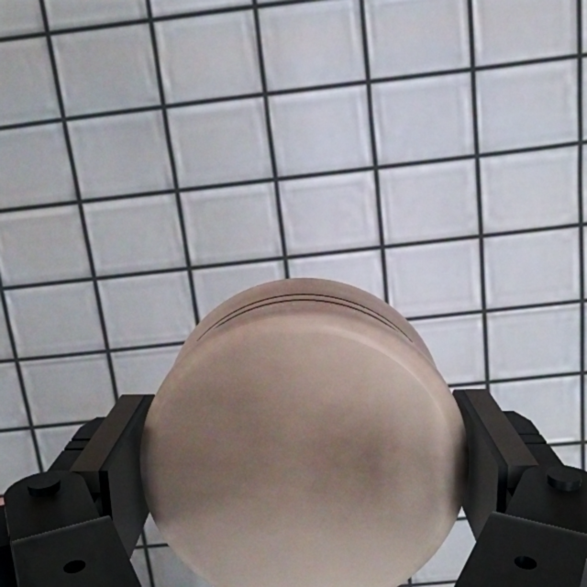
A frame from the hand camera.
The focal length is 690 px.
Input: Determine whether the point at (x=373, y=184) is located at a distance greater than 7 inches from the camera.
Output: yes
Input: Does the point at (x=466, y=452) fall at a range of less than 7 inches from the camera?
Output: yes
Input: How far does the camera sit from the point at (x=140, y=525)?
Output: approx. 5.3 inches
